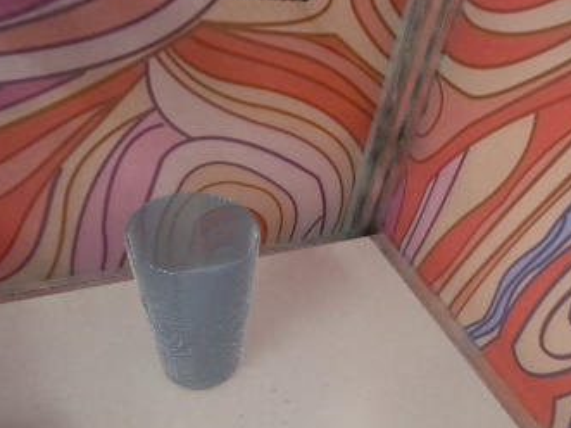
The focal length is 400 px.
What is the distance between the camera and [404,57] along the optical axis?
0.43 m

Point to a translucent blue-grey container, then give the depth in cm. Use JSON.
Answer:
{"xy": [216, 251], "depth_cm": 31.6}

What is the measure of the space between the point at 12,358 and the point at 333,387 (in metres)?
0.26

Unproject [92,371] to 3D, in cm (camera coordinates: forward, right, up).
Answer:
(32.0, -15.2, -12.7)

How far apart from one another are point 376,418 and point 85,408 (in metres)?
0.23

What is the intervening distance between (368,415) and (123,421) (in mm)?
190

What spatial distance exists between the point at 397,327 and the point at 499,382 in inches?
4.42

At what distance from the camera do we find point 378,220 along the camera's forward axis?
54.0 cm

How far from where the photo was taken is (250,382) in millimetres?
324

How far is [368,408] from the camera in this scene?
12.36 inches

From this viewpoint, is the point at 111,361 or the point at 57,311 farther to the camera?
the point at 57,311

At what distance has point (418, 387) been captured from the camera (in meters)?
0.33

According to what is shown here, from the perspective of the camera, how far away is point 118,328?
35.6cm

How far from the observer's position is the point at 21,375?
12.32 inches

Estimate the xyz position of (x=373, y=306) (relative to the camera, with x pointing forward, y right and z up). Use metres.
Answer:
(0.408, 0.095, -0.097)

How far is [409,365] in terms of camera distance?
0.35 m

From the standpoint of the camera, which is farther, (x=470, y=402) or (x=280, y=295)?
(x=280, y=295)
